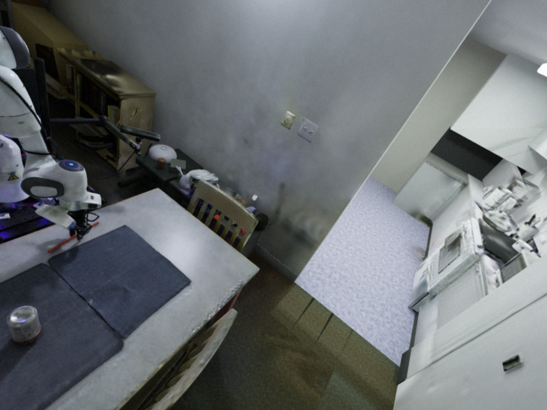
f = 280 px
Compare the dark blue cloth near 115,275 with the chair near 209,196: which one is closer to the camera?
The dark blue cloth is nearer.

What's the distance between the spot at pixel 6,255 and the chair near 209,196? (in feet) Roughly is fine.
roughly 3 feet

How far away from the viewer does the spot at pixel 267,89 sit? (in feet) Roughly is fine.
Roughly 6 feet from the viewpoint.

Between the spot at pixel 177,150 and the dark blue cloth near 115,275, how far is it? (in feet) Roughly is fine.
Around 5 feet, point to point.

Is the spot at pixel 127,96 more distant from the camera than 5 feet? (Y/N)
Y

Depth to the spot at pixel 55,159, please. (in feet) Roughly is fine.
It's roughly 3 feet from the lens.

